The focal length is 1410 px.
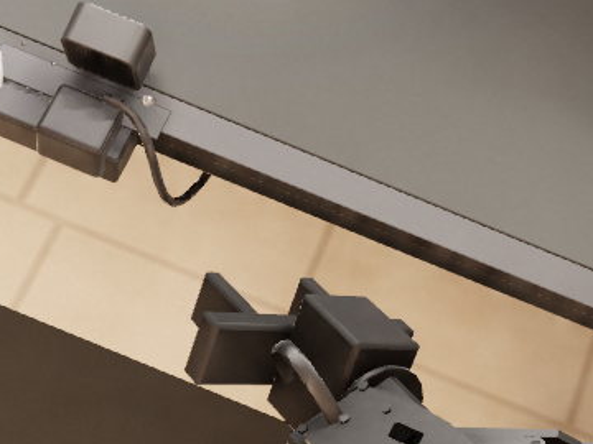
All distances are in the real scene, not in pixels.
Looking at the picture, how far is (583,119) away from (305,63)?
0.180 m

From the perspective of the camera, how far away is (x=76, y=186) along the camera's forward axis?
1684 millimetres

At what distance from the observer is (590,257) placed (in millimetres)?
847

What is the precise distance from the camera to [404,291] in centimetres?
167.6

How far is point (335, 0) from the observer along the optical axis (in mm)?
911

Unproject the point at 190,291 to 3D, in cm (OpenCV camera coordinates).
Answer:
(-12.3, 8.1, 163.9)

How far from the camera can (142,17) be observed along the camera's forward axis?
0.885 meters

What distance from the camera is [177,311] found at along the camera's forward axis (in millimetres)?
1625

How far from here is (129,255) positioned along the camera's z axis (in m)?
1.650

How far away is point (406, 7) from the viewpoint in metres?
0.917

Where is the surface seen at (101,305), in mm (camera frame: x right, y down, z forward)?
(-222, 95, 1616)

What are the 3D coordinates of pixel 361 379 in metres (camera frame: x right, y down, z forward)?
(0.024, 0.058, 0.515)

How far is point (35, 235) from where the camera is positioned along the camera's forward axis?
1.646m
